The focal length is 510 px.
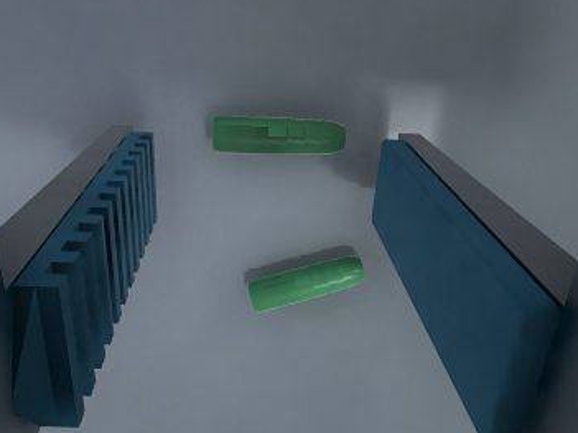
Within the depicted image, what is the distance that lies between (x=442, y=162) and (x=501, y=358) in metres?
0.035

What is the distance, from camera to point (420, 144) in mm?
83

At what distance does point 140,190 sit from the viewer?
7.4cm

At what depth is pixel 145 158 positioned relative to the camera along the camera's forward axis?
0.256 feet

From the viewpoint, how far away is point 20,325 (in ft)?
0.135

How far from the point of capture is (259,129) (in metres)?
0.090

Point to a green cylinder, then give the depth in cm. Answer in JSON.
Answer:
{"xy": [247, 130], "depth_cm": 9.0}

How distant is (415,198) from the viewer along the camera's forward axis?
0.070 meters

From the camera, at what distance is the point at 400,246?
76 mm

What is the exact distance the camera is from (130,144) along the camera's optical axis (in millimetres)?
76

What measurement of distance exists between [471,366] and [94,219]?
4.1 centimetres

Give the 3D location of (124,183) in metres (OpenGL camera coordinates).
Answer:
(-0.021, 0.004, -0.063)

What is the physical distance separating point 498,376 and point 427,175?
31 mm

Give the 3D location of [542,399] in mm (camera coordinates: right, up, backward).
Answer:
(22, -16, -46)

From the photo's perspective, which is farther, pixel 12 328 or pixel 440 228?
pixel 440 228

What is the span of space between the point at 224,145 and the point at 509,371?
0.195 ft
